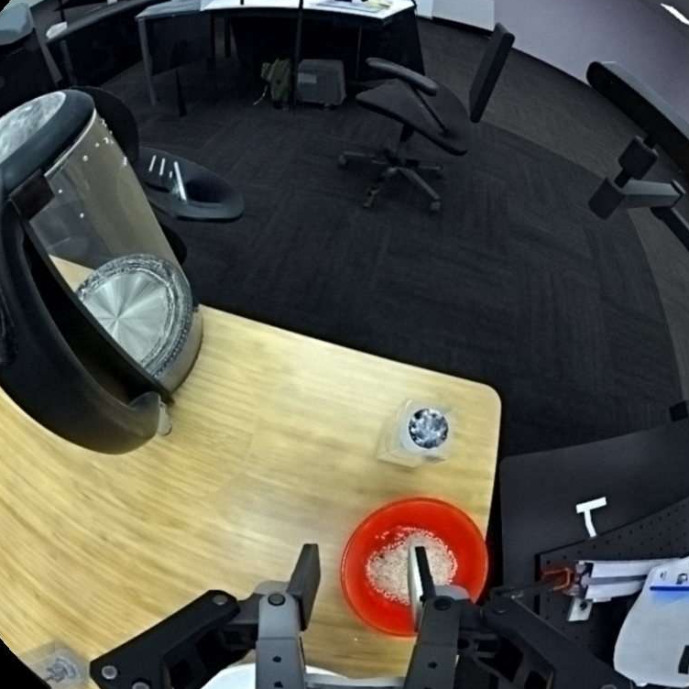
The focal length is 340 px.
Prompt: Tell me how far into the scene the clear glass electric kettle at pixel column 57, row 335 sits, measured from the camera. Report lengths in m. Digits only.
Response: 0.11

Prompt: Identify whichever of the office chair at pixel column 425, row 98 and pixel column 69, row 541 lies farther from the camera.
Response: office chair at pixel column 425, row 98

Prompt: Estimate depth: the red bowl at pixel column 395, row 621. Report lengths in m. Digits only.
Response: 0.19

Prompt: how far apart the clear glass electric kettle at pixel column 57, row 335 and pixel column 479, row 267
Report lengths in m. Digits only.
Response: 1.55

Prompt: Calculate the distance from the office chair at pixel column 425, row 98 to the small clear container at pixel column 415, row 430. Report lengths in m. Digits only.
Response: 1.61

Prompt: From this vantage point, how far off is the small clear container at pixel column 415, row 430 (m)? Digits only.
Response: 0.21

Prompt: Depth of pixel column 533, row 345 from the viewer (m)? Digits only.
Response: 1.28

